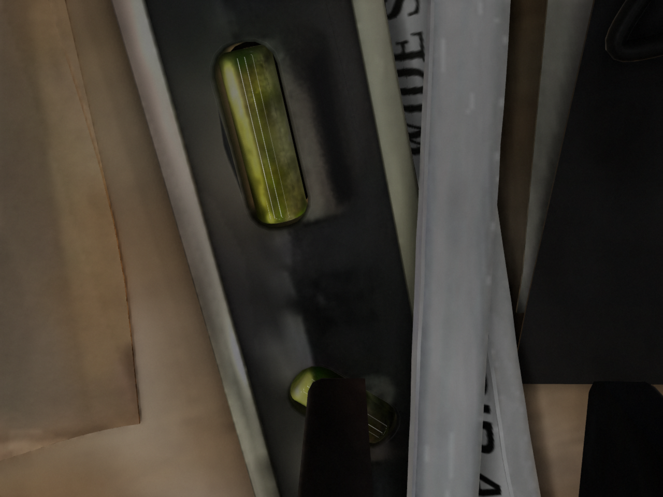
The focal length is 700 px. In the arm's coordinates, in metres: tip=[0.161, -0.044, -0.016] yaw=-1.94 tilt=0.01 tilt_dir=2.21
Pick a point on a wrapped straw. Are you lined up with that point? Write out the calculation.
Wrapped straw: at (445, 336)
Going straight down, the gripper lands at: (437, 341)
Offset right in the image: about 0.001 m
Offset up in the image: about 0.001 m
Image right, in the arm's axes = (cos(yaw), sin(yaw)) = (cos(-1.94), sin(-1.94)) = (-0.361, -0.933)
Image up, in the arm's axes = (-sin(yaw), cos(yaw)) = (0.933, -0.361)
Move = offset right * image right + offset up * image up = 0.001 * (-0.361, -0.933) + 0.001 * (0.933, -0.361) = (0.001, -0.001) m
New position = tip + move = (0.161, -0.044) + (0.001, -0.001) = (0.162, -0.045) m
Length of the move = sqrt(0.001^2 + (-0.001)^2) = 0.001 m
Lined up (within 0.02 m)? 0.001 < 0.02, so yes
